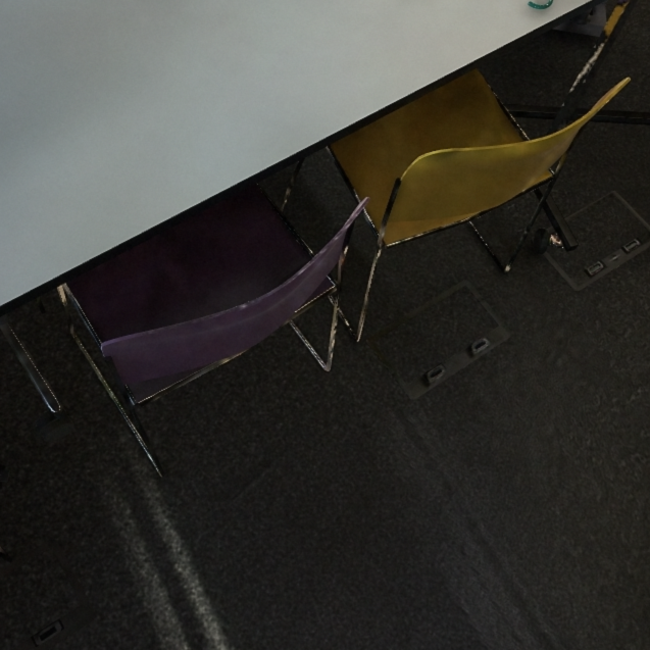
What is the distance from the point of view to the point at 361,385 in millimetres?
1856

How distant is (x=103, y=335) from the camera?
4.557 feet

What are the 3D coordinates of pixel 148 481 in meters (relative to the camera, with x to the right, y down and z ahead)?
(-0.408, 0.361, 1.702)

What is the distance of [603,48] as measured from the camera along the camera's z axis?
1.60 meters

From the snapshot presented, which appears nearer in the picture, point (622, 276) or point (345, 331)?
point (345, 331)

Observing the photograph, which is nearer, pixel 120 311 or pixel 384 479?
pixel 120 311

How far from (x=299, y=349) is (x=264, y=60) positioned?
2.561ft

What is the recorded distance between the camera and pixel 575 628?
1.65 metres

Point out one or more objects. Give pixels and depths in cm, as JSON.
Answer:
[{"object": "yellow chair", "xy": [475, 170], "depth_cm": 133.1}, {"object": "purple chair", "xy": [216, 290], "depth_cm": 148.8}]

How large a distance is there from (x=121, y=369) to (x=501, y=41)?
923 millimetres

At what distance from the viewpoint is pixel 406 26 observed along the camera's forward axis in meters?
1.39

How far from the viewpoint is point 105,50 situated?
1290 mm

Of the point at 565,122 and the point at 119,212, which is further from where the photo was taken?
the point at 565,122

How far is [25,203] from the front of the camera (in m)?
1.14

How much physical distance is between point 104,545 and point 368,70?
3.753ft

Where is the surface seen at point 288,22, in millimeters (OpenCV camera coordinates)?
(-68, -558, 1362)

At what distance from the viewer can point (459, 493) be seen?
175.8 centimetres

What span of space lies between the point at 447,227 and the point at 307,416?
57.2 cm
